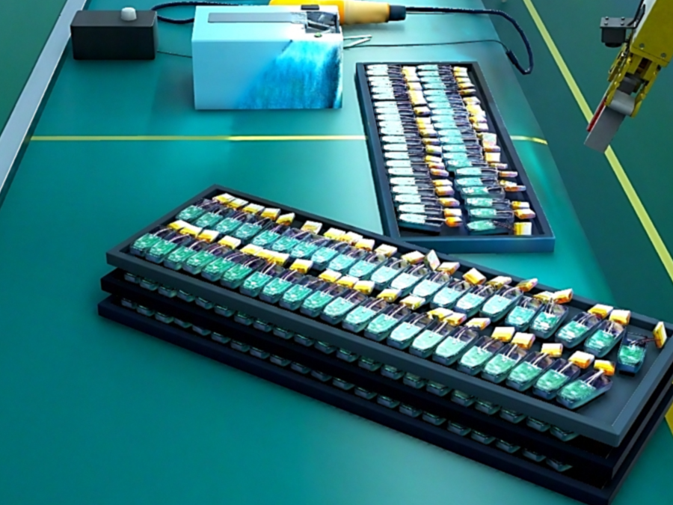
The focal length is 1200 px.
the black box located at <126, 31> distance from the circuit board located at <411, 219> ... 0.59 m
the light blue box located at <226, 63> ↔ the spot at pixel <644, 306> distance ... 1.49 m
camera depth of the spot at pixel <644, 306> ... 2.66 m
the spot at pixel <624, 84> → the spot at pixel <459, 1> length ... 0.65 m
sensor-to-light blue box located at <226, 63> distance ... 1.46 m
the spot at pixel <459, 1> camera range ... 1.87 m
